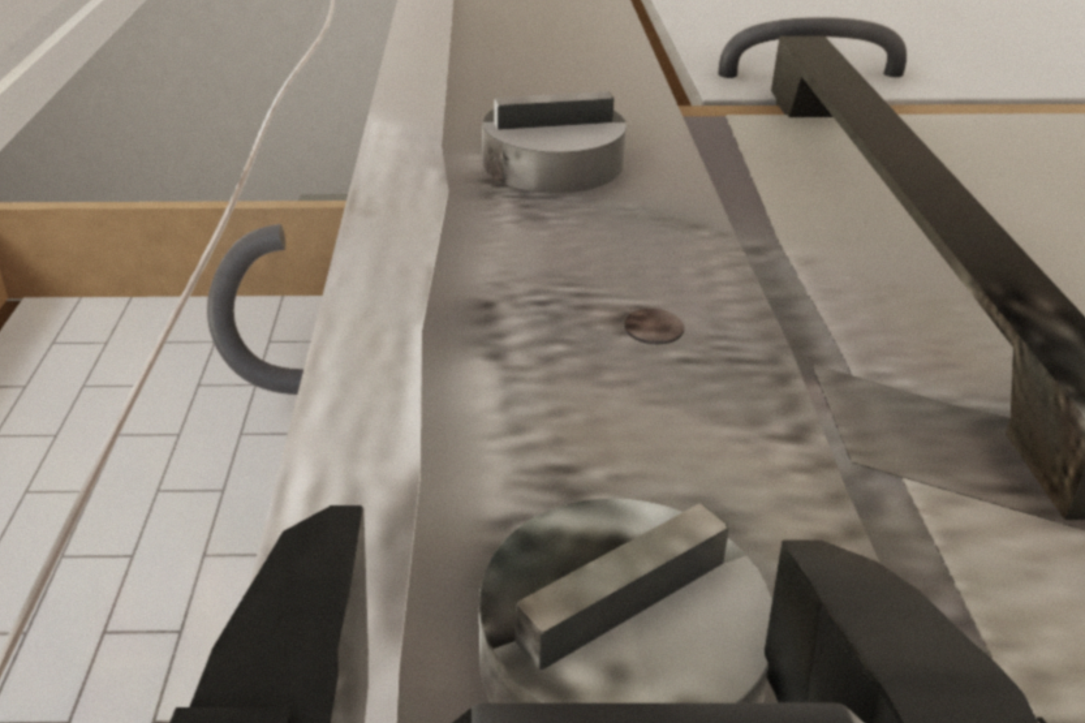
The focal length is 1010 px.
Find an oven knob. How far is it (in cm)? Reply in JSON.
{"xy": [580, 123], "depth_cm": 29.3}
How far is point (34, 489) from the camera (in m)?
0.570
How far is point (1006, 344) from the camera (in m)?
0.221
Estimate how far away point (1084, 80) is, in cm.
36.2
